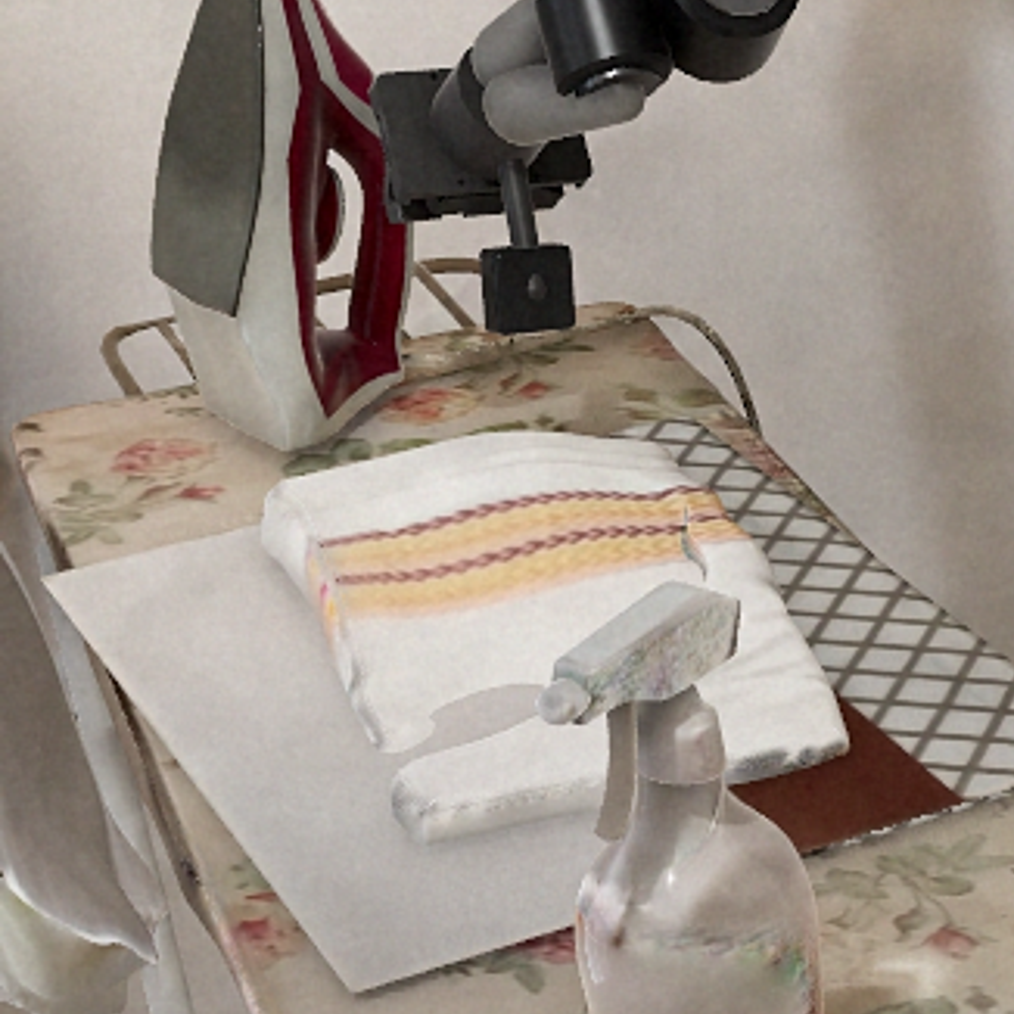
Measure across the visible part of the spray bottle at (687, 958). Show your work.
True size ≈ 8.6 cm
Endpoints: (578, 958), (820, 958)
Size in pixels = 820 - 578 = 242 px
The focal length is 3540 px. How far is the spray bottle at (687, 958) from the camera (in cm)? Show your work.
Depth = focal length · true size / size in pixels = 3540 · 8.6 / 242 = 125.8 cm
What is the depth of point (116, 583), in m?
1.722
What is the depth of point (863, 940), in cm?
138.5
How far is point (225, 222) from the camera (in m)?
1.811
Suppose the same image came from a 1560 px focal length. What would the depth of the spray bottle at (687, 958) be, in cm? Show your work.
Depth = focal length · true size / size in pixels = 1560 · 8.6 / 242 = 55.4 cm
